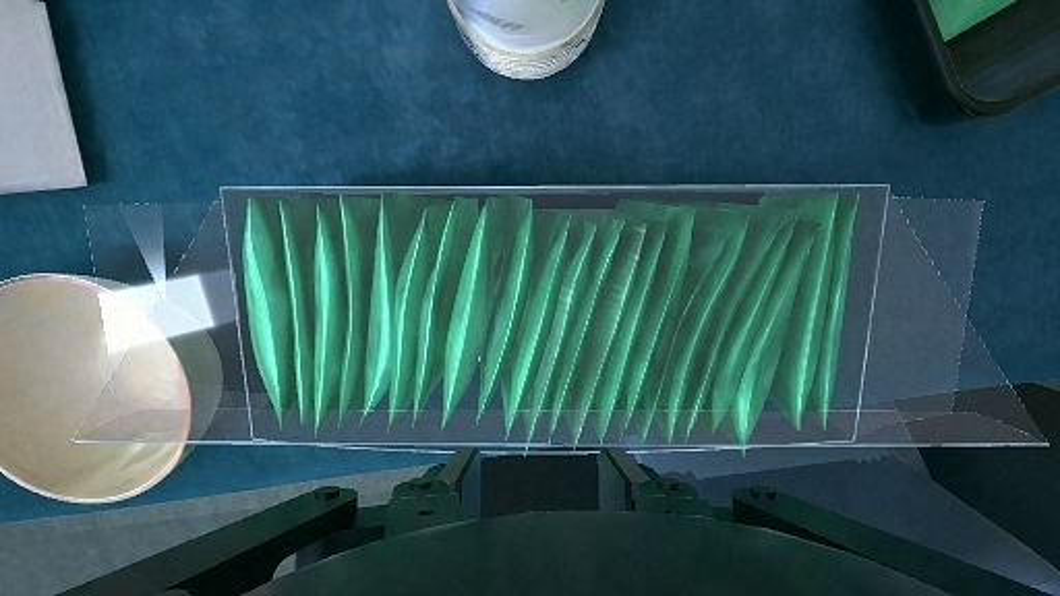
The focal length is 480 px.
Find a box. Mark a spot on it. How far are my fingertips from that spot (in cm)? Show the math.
Where the fingertips would meet: pixel (540, 487), depth ≈ 14.4 cm
Box: pixel (607, 334), depth ≈ 13.8 cm
Ahead = object depth - fingertip depth = 13.8 - 14.4 = -0.6 cm
Right of the fingertips ≈ 1.9 cm
Down from the fingertips ≈ -4.6 cm
Straight-line distance = √(ahead² + right² + down²) = √((-0.6)² + 1.9² + (-4.6)²) = 5.0 cm
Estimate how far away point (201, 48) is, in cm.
24.9
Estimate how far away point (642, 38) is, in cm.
24.7
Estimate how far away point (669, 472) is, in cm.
45.1
